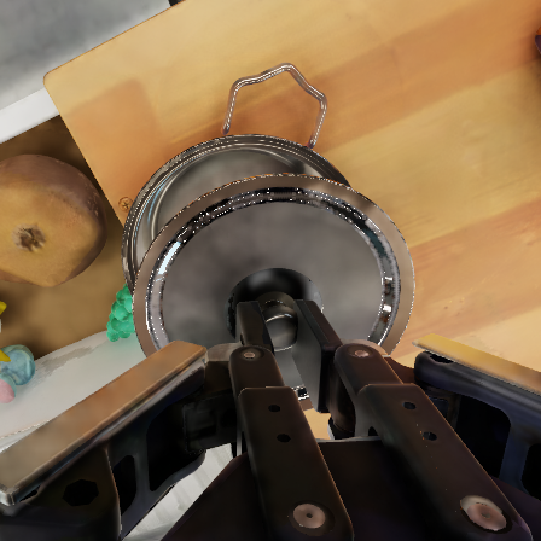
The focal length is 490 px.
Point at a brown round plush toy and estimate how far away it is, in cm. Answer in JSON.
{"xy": [46, 248], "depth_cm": 27.0}
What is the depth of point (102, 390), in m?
0.102
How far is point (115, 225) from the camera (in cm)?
32.4
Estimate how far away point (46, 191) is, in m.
0.256
